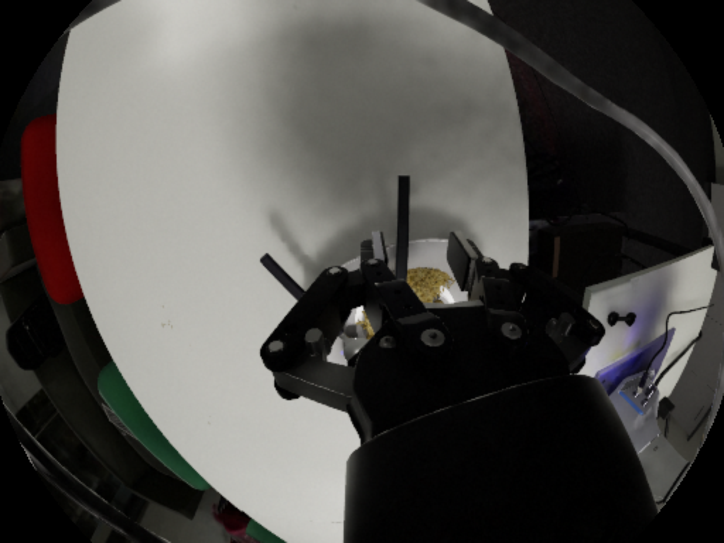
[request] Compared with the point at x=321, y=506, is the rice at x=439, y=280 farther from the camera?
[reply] nope
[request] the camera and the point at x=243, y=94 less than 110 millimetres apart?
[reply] nope
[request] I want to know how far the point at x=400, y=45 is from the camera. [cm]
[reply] 20.3 centimetres
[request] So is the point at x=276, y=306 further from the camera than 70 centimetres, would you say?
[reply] nope
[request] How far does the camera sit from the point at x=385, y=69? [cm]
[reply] 21.3 centimetres
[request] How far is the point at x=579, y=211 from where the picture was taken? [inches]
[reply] 36.6 inches
